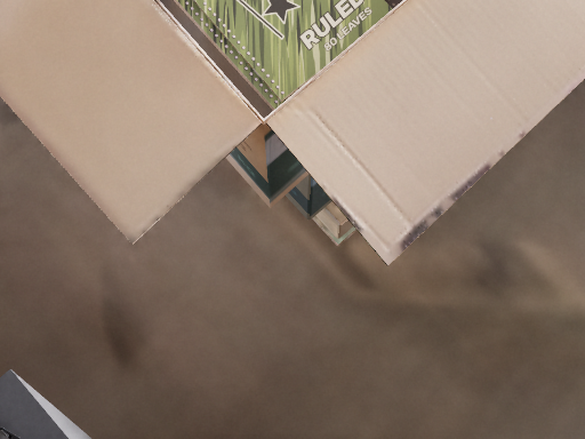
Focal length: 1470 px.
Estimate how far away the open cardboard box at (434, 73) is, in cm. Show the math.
Actual size: about 16.9 cm
Edges: (387, 18), (504, 155)
Apparent size = sqrt((504 - 387)^2 + (155 - 18)^2) = 180 px
Depth = focal length * actual size / apparent size = 1470 * 16.9 / 180 = 138.0 cm
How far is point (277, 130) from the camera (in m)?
1.350
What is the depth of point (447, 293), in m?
2.044
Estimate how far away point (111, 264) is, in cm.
205.4
